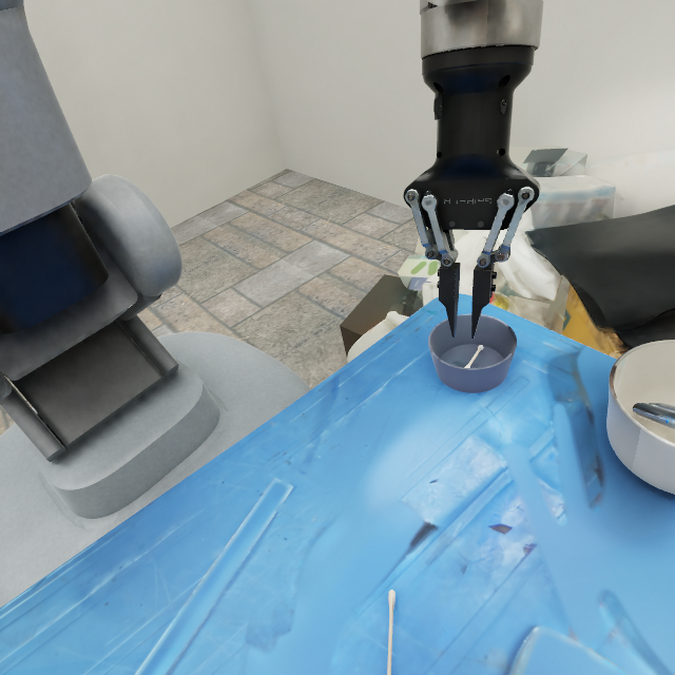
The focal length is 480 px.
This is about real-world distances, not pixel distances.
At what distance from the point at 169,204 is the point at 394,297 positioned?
129.4 cm

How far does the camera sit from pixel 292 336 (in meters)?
1.332

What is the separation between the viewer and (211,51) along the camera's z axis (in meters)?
1.917

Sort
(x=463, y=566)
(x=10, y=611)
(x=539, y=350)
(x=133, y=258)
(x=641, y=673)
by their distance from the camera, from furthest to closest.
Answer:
(x=133, y=258), (x=539, y=350), (x=10, y=611), (x=463, y=566), (x=641, y=673)

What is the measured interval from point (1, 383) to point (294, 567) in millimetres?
352

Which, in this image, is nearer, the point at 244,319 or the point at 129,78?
the point at 244,319

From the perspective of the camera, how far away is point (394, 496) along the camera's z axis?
0.382 m

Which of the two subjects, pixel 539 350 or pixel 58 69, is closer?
pixel 539 350

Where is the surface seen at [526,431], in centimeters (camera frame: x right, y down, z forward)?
(15.9, 7.9, 40.6)

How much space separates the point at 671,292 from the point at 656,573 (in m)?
0.543

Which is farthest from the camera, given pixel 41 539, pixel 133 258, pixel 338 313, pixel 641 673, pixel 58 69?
pixel 58 69

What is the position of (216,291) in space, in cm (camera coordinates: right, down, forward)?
(-39.9, -15.1, 159.1)

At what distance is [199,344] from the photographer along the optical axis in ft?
3.040

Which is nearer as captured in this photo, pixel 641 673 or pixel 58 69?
pixel 641 673

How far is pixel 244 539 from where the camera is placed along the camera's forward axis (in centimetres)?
37.6

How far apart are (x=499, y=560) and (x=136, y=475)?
494 millimetres

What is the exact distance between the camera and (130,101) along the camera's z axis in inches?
70.03

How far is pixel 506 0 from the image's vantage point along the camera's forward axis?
10.71 inches

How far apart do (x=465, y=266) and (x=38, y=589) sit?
2.742 feet

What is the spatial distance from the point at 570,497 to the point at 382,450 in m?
0.148

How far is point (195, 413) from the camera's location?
693 mm

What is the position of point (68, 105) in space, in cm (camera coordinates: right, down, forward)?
(-92.2, -79.2, 164.9)

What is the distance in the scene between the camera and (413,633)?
0.306 m
